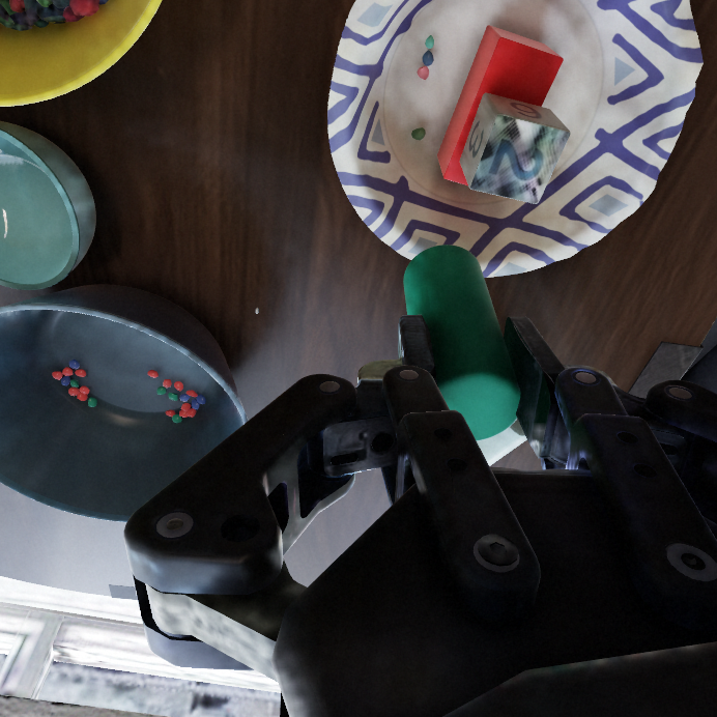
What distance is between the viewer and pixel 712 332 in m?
1.21

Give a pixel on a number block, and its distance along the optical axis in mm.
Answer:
(494, 161), 211 mm

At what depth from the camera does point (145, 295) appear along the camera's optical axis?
0.997 feet

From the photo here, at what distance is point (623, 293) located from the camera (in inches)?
12.71

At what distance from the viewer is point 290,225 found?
29.6 cm

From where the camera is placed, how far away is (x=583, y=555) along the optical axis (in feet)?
0.27

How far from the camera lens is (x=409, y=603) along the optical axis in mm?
73

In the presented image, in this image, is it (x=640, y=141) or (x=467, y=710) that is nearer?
(x=467, y=710)

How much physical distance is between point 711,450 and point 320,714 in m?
0.10

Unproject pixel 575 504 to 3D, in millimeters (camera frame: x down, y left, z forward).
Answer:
(24, -36, 92)

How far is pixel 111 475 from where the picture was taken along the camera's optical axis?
37.0cm

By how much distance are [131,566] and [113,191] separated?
0.823 ft

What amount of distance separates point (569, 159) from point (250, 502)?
0.25 meters

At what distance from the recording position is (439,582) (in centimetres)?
7.6

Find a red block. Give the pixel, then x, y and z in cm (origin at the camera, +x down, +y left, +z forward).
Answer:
[518, 69], at (-11.5, -6.4, 21.8)

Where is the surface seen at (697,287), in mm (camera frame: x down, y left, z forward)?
(-41, -196, 320)

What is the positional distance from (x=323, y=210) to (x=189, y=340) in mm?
98

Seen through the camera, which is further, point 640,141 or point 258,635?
point 640,141

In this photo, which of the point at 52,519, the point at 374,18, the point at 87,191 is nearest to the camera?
the point at 374,18
